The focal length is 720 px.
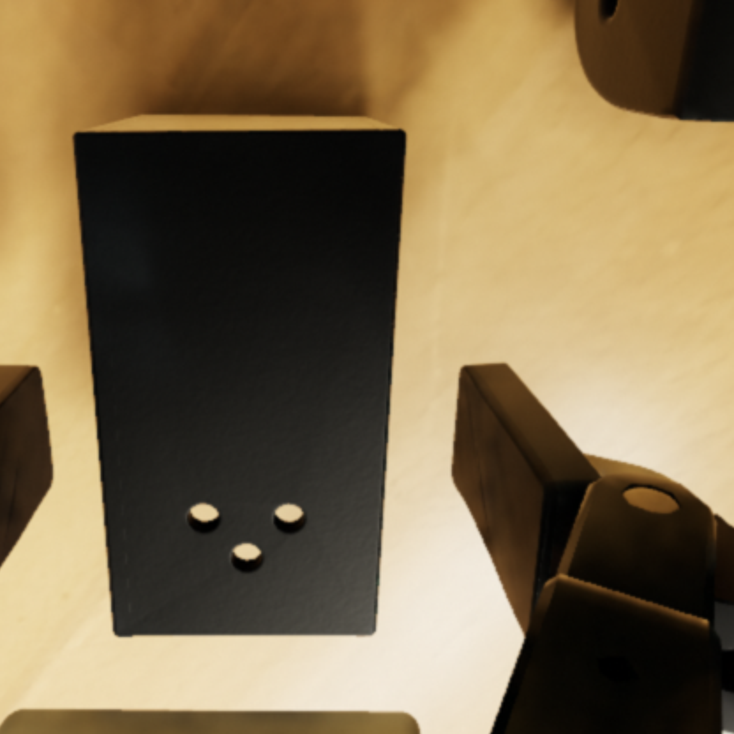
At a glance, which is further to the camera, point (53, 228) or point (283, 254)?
point (53, 228)

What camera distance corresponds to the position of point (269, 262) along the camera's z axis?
0.322 ft

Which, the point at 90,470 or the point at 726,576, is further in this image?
the point at 90,470

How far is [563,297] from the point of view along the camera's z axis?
15.4 cm

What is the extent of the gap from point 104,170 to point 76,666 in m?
0.135

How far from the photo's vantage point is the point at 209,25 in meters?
0.126

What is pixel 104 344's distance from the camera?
99 millimetres

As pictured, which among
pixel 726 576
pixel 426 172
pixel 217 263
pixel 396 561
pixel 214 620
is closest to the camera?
pixel 726 576

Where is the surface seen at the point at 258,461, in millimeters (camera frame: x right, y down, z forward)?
(-17, 14, 109)

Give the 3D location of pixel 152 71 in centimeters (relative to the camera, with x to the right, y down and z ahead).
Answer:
(-4.0, -5.5, 12.8)

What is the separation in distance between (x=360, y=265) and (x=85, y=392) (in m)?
0.079

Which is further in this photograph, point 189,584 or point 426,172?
point 426,172

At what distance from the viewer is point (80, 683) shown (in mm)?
176

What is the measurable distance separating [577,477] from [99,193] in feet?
0.226

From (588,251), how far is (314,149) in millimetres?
77

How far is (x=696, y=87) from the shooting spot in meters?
0.097

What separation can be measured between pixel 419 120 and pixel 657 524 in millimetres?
92

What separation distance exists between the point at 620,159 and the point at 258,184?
0.083 m

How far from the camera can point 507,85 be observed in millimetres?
137

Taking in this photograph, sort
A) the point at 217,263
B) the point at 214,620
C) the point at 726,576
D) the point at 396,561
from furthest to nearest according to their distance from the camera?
the point at 396,561 → the point at 214,620 → the point at 217,263 → the point at 726,576

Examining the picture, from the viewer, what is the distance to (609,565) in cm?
6.4

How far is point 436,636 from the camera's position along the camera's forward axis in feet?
0.598

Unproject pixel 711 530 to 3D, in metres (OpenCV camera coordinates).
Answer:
(0.032, 0.015, 0.071)
